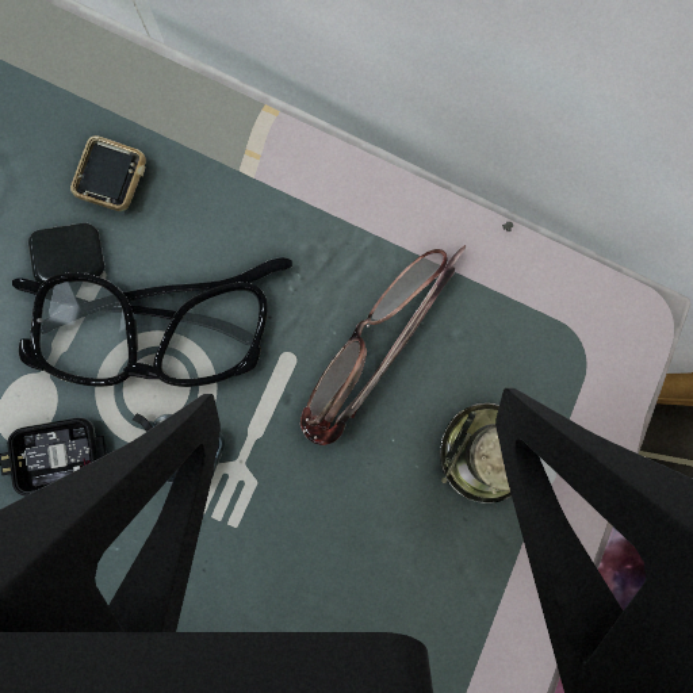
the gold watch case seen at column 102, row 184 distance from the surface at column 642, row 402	385 mm
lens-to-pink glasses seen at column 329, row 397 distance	258 mm
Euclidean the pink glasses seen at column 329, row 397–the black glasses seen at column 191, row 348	90 mm
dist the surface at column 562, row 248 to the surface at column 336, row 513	238 mm
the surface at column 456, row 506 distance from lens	283 mm
